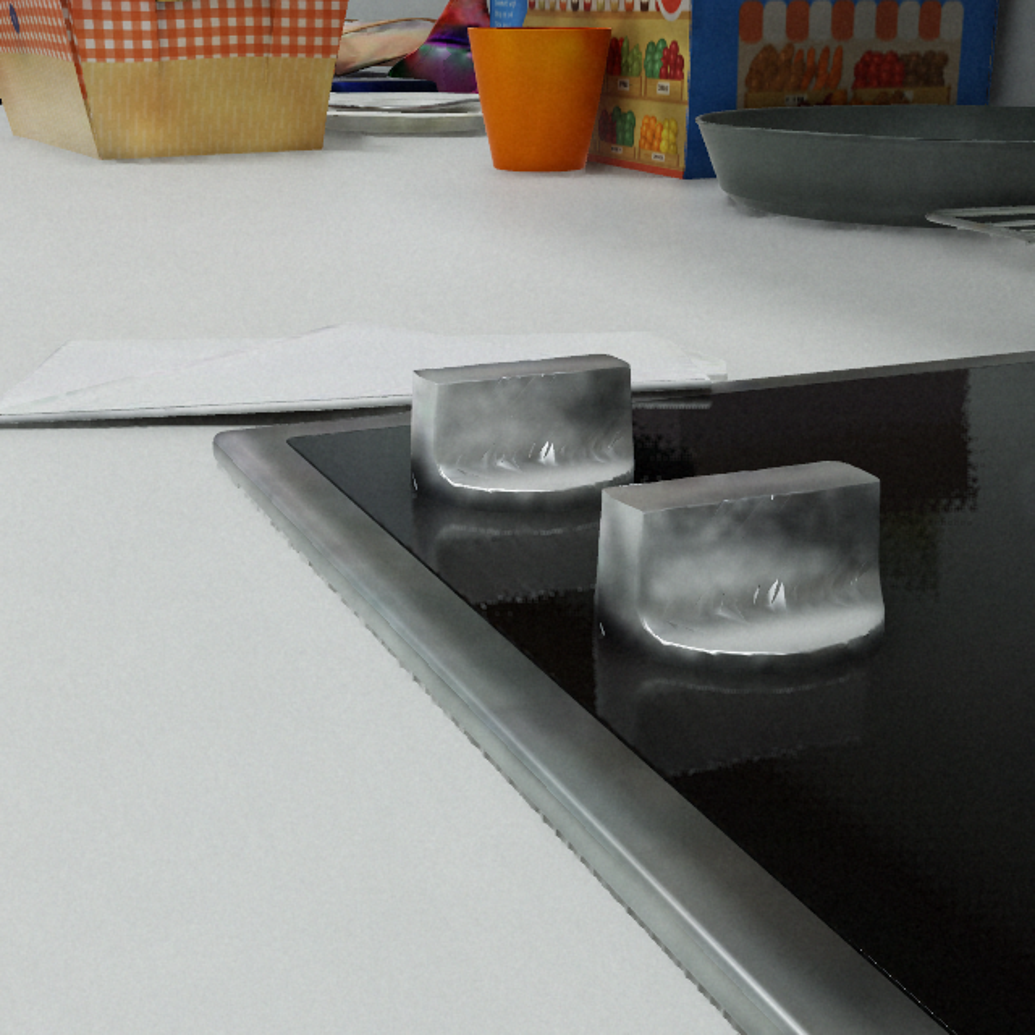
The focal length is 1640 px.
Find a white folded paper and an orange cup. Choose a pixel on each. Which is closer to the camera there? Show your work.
White folded paper: pixel (254, 380), depth ≈ 37.8 cm
Orange cup: pixel (550, 126), depth ≈ 89.2 cm
Compare the depths: 37.8 < 89.2
Closer: white folded paper
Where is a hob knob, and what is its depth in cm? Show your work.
Location: (494, 440)
Edge pixels: (410, 439), (632, 431)
Size in pixels = sqrt((632 - 410)^2 + (439 - 431)^2) = 222 px
Actual size ≈ 4.1 cm
Depth = focal length * actual size / size in pixels = 1640 * 4.1 / 222 = 30.3 cm
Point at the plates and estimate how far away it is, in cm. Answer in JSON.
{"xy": [367, 123], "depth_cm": 116.8}
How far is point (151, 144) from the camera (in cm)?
98.3
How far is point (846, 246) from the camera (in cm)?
63.4
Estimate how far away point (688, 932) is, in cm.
15.7
